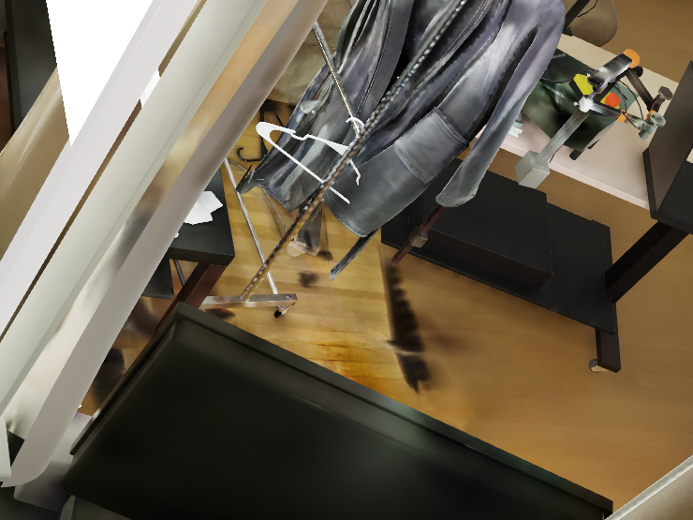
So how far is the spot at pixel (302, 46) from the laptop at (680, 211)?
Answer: 1.31 metres.
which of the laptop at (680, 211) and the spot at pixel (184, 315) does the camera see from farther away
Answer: The laptop at (680, 211).
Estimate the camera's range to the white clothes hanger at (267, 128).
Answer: 4.14 metres.
